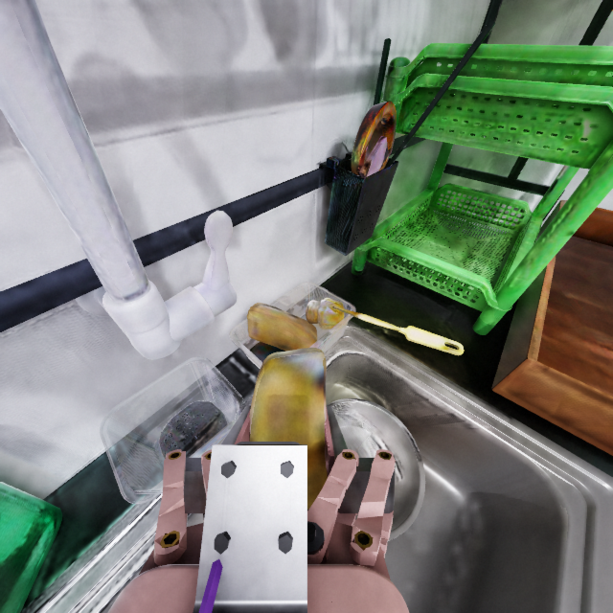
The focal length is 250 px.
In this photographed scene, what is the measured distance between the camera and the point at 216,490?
0.069 m

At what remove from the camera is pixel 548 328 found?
386 mm

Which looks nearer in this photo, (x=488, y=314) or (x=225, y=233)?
(x=225, y=233)

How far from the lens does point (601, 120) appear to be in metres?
0.249

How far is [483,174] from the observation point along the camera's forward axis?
63.2cm

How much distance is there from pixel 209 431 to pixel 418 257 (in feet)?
1.314

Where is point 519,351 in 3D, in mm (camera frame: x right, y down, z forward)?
(249, 53, 298)

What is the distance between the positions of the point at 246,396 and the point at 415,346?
27.4cm

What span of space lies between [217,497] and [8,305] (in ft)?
0.670

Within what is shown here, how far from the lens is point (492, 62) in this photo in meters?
0.273

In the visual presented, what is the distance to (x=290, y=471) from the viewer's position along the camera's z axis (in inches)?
2.70

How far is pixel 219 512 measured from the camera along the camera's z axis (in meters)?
0.067

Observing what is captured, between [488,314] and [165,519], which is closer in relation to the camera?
[165,519]

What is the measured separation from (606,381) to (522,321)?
0.116 metres

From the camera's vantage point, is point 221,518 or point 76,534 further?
point 76,534

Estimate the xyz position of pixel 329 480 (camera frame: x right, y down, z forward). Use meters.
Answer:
(0.010, 0.077, 0.112)

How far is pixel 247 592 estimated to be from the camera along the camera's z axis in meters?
0.062

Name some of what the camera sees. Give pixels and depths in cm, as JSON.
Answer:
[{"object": "white faucet handle", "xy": [215, 234], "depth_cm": 18.9}, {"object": "green plastic rack", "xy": [565, 83], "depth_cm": 24.8}, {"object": "yellow-brown sponge", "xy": [277, 327], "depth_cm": 35.1}, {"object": "black utensil holder", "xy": [360, 199], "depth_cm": 33.1}, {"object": "black rod", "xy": [468, 56], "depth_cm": 26.1}]
